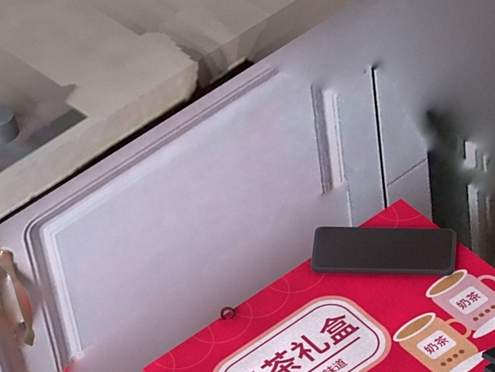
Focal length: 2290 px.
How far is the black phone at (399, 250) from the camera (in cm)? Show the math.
Actual size: about 16.6 cm
Edge pixels: (312, 249), (455, 252)
Size in pixels = sqrt((455 - 312)^2 + (252 - 249)^2) = 143 px
Distance from the camera = focal length * actual size / size in pixels = 2290 * 16.6 / 143 = 265.8 cm
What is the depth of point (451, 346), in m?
2.549
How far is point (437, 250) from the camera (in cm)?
265.6
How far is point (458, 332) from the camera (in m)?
2.565
